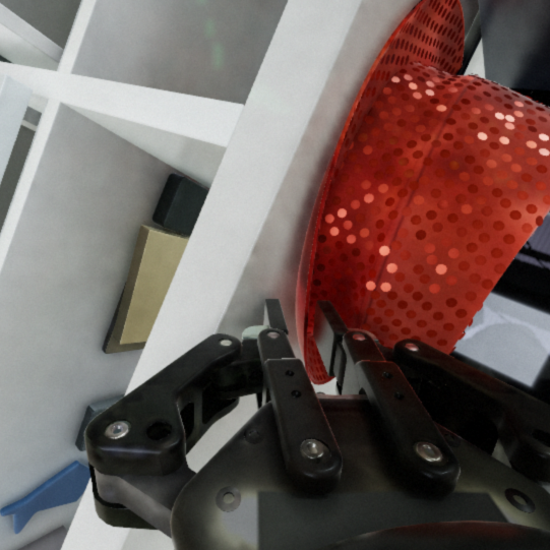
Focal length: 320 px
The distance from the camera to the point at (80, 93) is 21.5 centimeters.
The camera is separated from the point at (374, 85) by 16.6 centimeters.
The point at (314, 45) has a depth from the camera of 13.6 centimeters.
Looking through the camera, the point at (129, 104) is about 18.8 centimeters away.
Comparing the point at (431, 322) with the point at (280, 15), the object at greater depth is the point at (280, 15).
